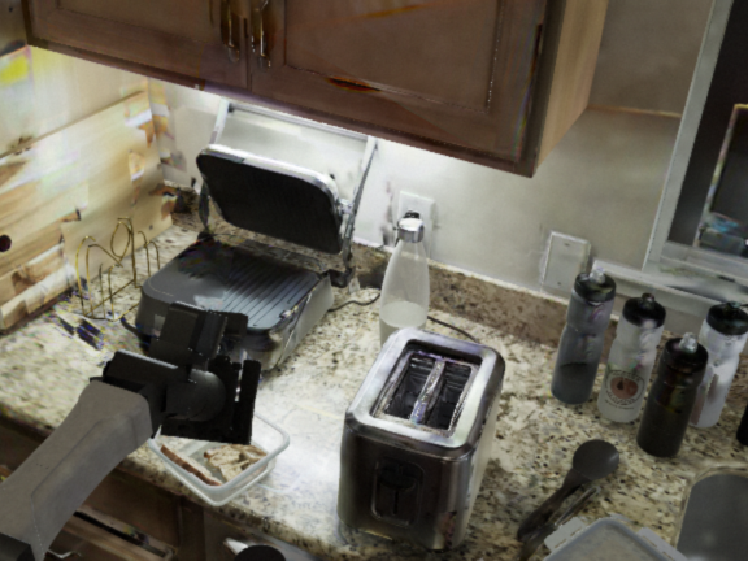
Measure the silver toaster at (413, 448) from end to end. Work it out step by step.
Physical size ≈ 30.9 cm
Opposite edges: (389, 538), (444, 335)
Size in pixels = √((444 - 389)² + (538 - 335)²) = 210 px
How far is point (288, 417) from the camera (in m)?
1.478
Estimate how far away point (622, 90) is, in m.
1.432
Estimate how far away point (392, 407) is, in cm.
131.6
